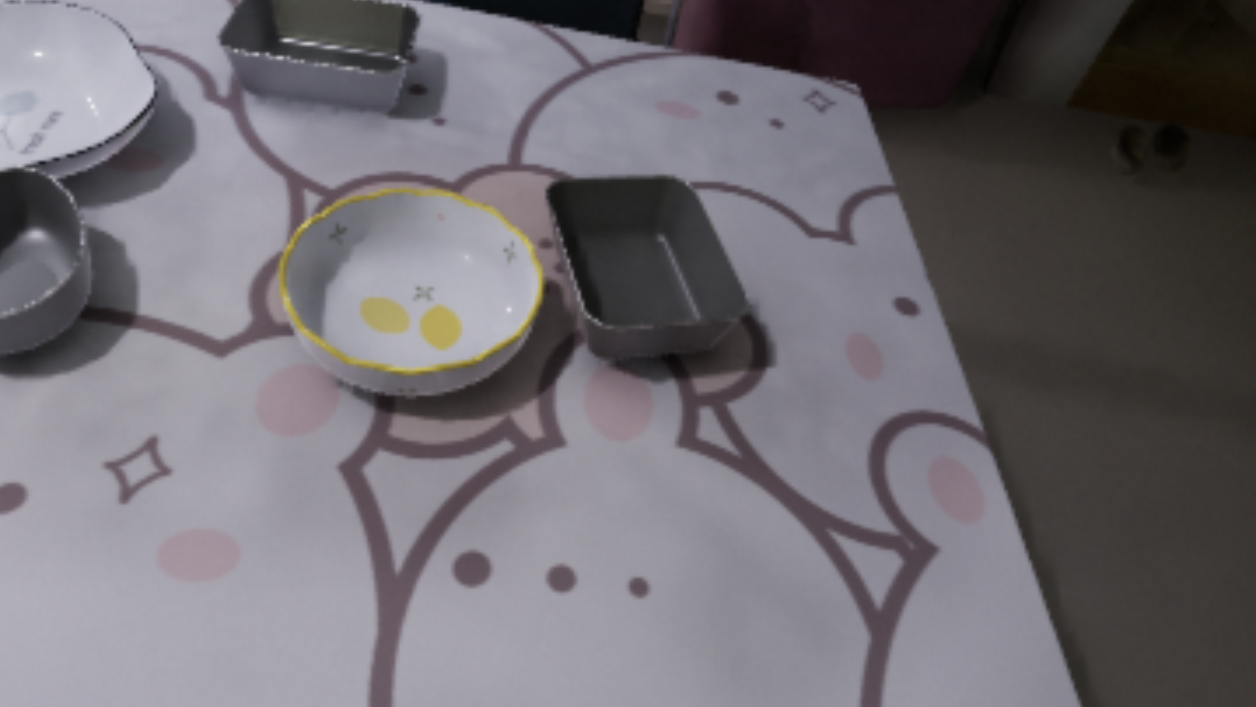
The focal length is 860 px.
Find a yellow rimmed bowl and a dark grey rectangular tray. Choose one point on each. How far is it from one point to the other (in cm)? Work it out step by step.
Yellow rimmed bowl: at (376, 295), depth ≈ 51.2 cm
Dark grey rectangular tray: at (631, 260), depth ≈ 57.5 cm
Difference across the image ≈ 15.7 cm
Depth difference = 57.5 − 51.2 = 6.3 cm
Total distance = √(difference across the image² + depth difference²) = √(15.7² + 6.3²) = 16.9 cm
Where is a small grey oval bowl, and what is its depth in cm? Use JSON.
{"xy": [15, 281], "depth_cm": 47.8}
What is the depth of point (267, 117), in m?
0.616
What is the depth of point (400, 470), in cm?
43.8
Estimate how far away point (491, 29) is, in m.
0.752
